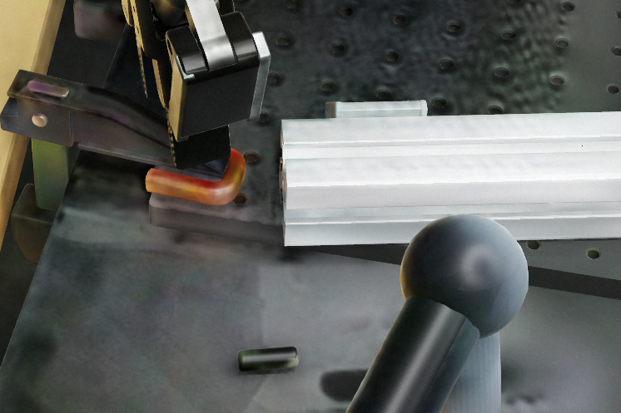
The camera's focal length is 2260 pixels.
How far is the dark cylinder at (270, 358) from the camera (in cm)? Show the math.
Real size ≈ 2.5 cm
Edges: (237, 361), (297, 356)
Size in pixels = √((297 - 237)² + (361 - 356)²) = 60 px
Distance = focal length × real size / size in pixels = 2260 × 2.5 / 60 = 94.2 cm
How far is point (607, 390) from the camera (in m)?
0.92
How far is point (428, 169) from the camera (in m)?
0.93
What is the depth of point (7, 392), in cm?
91.7
